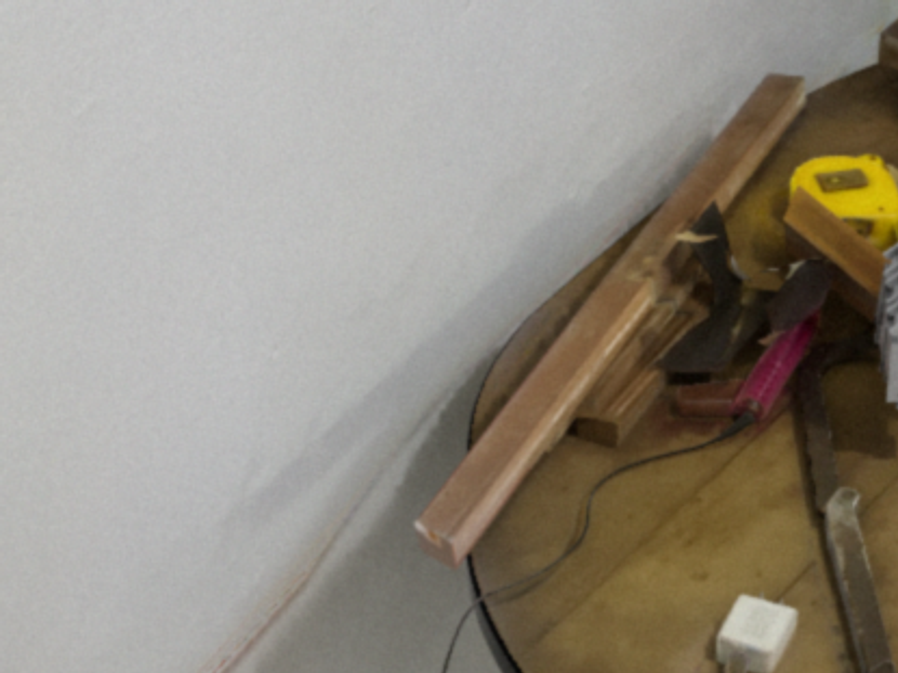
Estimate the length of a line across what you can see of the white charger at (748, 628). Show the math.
Real span ≈ 4.6 cm
Edge pixels: (727, 618), (787, 648)
Span in the image = √((787 − 727)² + (648 − 618)²) = 67 px
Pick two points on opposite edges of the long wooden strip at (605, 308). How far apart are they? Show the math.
Real span ≈ 4.2 cm
Edge pixels: (590, 296), (633, 329)
Span in the image = √((633 − 590)² + (329 − 296)²) = 54 px
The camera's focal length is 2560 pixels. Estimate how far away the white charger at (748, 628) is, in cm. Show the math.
Distance = focal length × real span / span in the image = 2560 × 4.6 / 67 = 175.8 cm
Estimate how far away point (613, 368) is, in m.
1.954
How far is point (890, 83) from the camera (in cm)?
236.2
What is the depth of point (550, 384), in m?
1.895
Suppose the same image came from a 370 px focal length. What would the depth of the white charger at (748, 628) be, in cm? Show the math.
Distance = focal length × real span / span in the image = 370 × 4.6 / 67 = 25.4 cm
